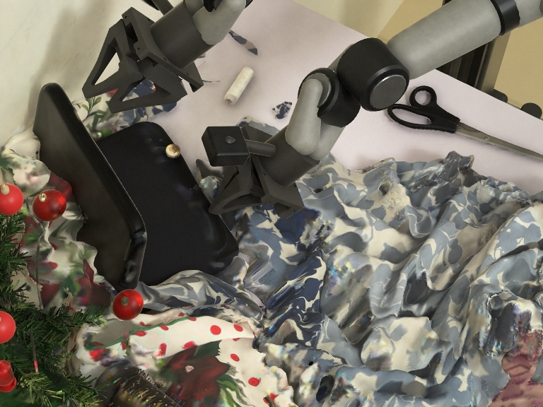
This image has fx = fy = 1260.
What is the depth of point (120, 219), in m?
1.328
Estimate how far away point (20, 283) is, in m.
1.394
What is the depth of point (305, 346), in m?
1.374
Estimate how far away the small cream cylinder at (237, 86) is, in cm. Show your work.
Actual span ≈ 5.7 cm
Edges: (227, 103), (250, 67)
Span in the image = √((250 − 227)² + (103 − 67)²) = 43 px
Depth = focal length × actual span ÷ span in the image = 1260 × 5.7 ÷ 43 = 167.0 cm
